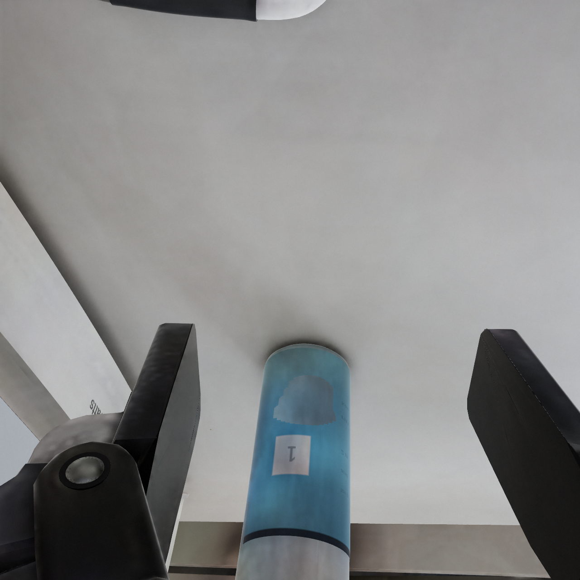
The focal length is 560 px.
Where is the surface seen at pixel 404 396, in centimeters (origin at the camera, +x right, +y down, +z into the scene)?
(8.8, 8.1, 42.8)

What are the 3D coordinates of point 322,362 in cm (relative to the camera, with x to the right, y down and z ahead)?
(2.2, 4.9, 37.7)

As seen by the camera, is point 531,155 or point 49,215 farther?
point 49,215

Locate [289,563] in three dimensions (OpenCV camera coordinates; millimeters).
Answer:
(0, 140, 285)

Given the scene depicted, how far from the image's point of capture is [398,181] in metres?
0.290

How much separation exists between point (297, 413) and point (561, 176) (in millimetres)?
199

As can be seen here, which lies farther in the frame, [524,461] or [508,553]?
[508,553]

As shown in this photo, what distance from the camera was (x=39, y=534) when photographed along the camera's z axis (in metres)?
0.062

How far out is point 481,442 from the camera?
11.0cm

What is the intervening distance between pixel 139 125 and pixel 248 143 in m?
0.055

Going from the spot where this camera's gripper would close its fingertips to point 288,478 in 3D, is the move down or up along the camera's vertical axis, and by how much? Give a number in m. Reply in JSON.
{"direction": "down", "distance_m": 0.095}

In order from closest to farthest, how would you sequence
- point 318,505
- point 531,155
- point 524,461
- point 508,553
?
point 524,461, point 531,155, point 318,505, point 508,553

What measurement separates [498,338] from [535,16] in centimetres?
18.3

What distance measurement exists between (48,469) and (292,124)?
0.751ft

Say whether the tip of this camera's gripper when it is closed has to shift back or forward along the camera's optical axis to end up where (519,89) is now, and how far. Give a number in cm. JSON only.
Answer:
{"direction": "forward", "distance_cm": 13.0}

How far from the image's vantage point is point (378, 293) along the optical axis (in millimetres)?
350

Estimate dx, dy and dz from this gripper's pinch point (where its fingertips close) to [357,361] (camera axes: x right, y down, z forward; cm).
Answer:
(3.8, 3.9, 28.2)

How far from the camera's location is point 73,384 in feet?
1.144

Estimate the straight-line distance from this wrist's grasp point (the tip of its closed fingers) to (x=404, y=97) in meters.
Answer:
0.176

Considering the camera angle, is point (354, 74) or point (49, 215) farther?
point (49, 215)

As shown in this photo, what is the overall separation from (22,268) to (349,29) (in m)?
0.211

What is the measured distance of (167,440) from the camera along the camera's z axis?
0.085 metres

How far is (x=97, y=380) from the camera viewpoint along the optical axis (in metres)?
0.378

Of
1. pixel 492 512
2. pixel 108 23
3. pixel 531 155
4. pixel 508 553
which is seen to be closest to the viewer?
pixel 108 23

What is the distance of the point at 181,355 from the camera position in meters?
0.096

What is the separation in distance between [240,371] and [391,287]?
141 millimetres

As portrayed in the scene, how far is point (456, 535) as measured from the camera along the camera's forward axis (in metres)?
0.945
